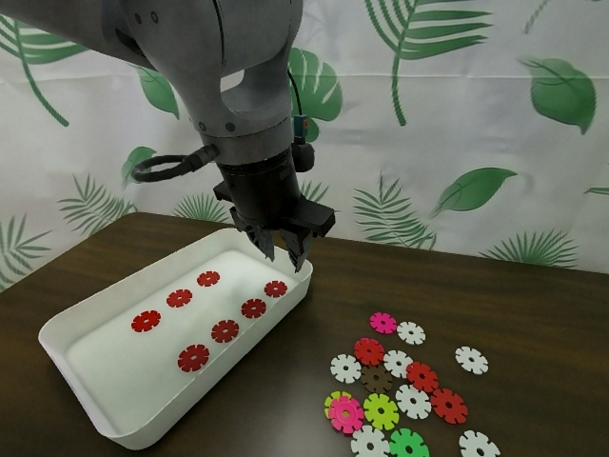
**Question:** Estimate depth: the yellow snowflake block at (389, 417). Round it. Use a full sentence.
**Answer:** From where the picture was taken, the yellow snowflake block at (389, 417) is about 0.26 m away.

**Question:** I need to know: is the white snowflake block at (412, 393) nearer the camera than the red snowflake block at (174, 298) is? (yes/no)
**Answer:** yes

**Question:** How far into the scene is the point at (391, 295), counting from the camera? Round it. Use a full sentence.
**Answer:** The camera sees the point at (391, 295) at a depth of 0.40 m.

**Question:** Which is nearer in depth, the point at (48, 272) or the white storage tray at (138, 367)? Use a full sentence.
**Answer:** Out of the point at (48, 272) and the white storage tray at (138, 367), closest to the camera is the white storage tray at (138, 367).

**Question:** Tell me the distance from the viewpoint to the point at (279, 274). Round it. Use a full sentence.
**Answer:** The point at (279, 274) sits 0.43 m from the camera.

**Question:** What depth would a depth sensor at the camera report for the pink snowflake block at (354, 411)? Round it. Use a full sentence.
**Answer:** Measured from the camera, the pink snowflake block at (354, 411) is 0.27 m away.

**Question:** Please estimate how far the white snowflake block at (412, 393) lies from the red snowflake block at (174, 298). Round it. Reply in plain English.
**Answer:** Straight-line distance, the white snowflake block at (412, 393) to the red snowflake block at (174, 298): 0.30 m.

